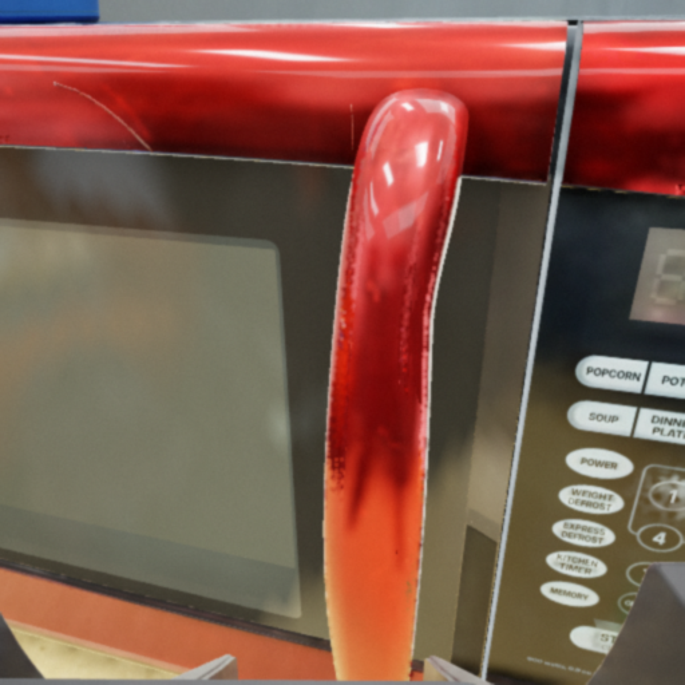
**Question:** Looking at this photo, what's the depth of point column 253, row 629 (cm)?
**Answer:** 25.0 cm

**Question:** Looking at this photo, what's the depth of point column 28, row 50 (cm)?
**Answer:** 16.6 cm

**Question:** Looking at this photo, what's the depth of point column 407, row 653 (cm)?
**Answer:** 17.4 cm

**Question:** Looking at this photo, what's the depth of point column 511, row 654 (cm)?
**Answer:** 22.1 cm

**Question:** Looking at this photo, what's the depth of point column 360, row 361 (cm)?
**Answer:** 13.4 cm

